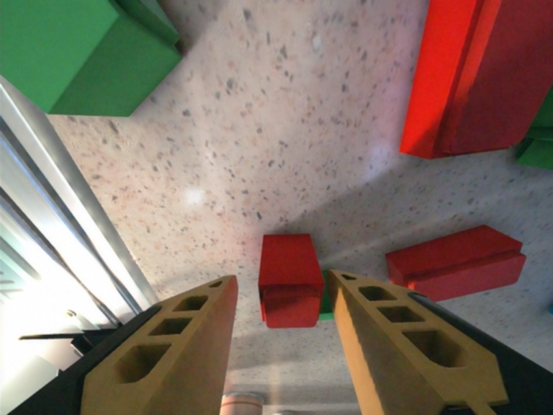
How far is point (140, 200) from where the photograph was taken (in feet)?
0.32

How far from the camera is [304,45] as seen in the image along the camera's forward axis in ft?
0.22

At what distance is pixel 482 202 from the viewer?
10.0 cm

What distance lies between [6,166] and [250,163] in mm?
135

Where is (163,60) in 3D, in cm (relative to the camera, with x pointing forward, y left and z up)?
(6.2, 4.3, 5.6)

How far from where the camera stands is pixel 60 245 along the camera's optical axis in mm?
116

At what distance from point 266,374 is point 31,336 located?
260mm

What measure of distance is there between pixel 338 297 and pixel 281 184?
6.3 cm

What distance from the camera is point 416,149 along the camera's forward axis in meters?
0.07

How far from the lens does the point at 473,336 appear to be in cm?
4.1

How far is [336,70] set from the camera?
7.0 centimetres

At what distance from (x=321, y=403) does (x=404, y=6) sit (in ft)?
1.53

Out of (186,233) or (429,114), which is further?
(186,233)

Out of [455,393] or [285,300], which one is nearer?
[455,393]

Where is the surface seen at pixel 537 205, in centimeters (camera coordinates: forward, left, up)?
(10.2, -16.4, 0.1)

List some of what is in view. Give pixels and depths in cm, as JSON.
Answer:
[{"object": "small red toy brick", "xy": [284, 266], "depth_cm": 8.5}]

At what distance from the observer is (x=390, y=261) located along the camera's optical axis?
11.4 cm

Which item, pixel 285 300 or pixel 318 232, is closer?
pixel 285 300
